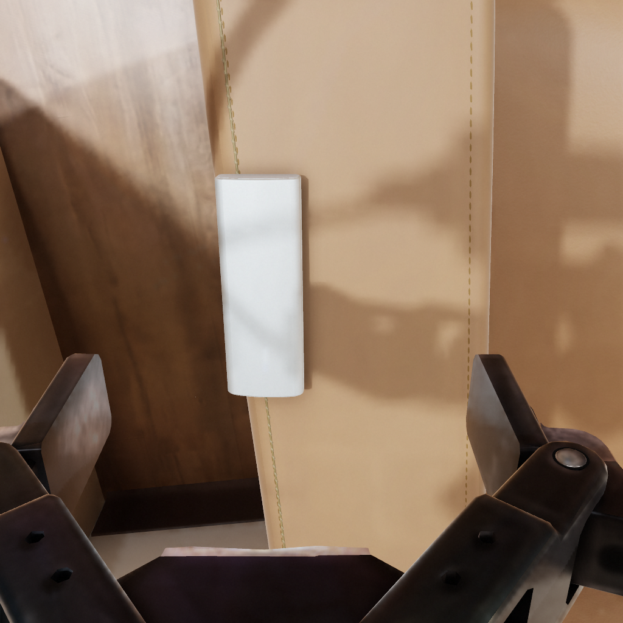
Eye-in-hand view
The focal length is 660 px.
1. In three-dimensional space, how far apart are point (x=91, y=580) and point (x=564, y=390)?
They're about 52.9cm apart.
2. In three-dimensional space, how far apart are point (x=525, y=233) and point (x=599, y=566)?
They're about 41.1cm apart.
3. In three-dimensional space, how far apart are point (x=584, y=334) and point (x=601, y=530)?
They're about 44.9cm apart.
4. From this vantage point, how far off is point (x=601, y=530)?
I'd estimate 10.7cm.
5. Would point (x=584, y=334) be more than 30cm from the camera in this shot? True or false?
True
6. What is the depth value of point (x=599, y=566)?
The depth is 10.9cm.
